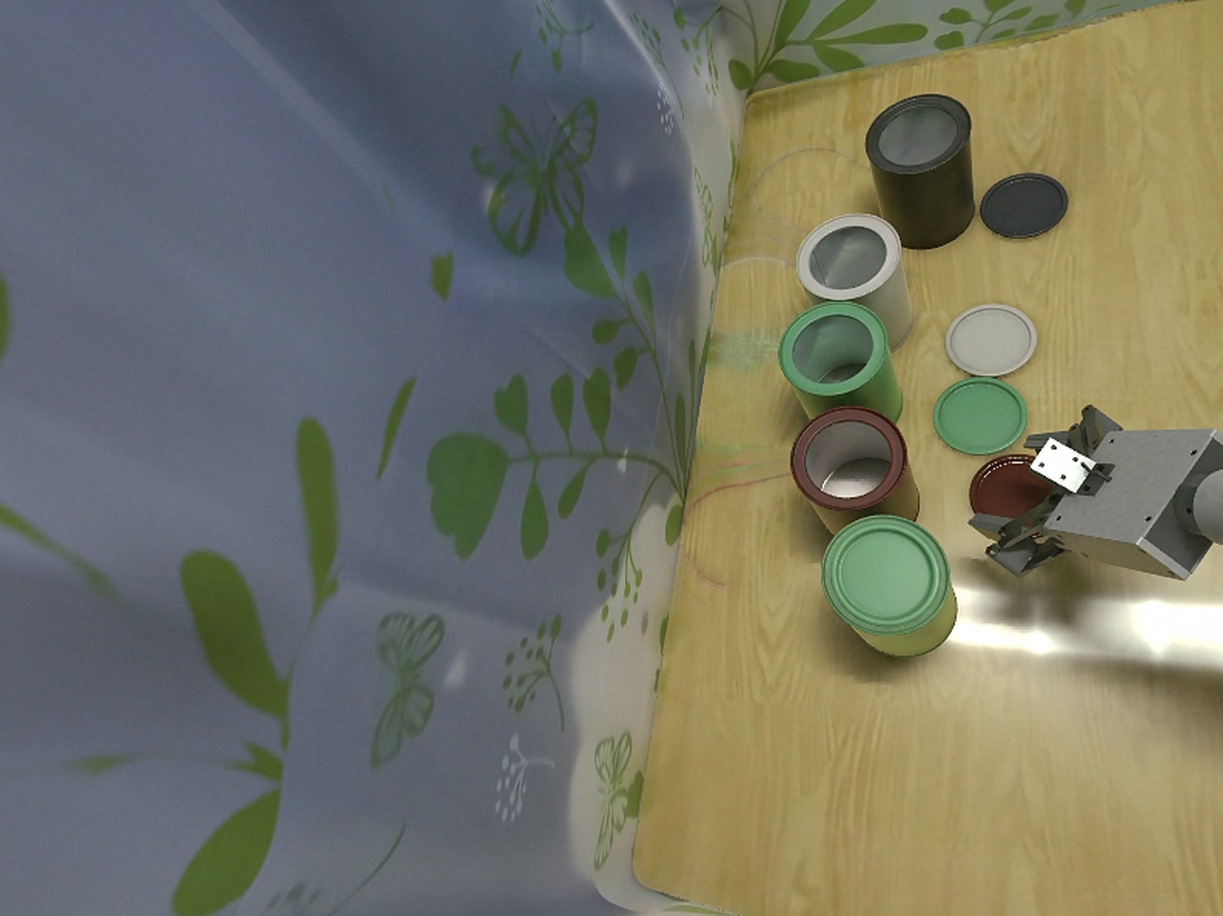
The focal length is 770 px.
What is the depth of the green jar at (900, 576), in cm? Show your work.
Physical size ≈ 10.2 cm
Opposite edges: (851, 626), (937, 540)
Size in the image = √((937 − 851)² + (626 − 540)²) = 122 px
Distance = focal length × physical size / size in the image = 770 × 10.2 / 122 = 64.4 cm
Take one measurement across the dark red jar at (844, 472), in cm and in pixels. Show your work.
Physical size ≈ 9.9 cm
Opposite edges: (796, 485), (907, 456)
Size in the image = √((907 − 796)² + (485 − 456)²) = 115 px
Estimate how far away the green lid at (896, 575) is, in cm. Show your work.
Physical size ≈ 8.8 cm
Opposite edges: (830, 575), (940, 575)
Size in the image = 940 − 830 = 110 px
Distance = focal length × physical size / size in the image = 770 × 8.8 / 110 = 61.6 cm
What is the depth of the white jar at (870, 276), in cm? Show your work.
Physical size ≈ 13.1 cm
Opposite edges: (805, 238), (910, 300)
Size in the image = √((910 − 805)² + (300 − 238)²) = 122 px
Distance = focal length × physical size / size in the image = 770 × 13.1 / 122 = 82.7 cm
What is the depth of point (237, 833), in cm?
35.5
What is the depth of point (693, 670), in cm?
83.4
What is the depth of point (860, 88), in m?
1.032
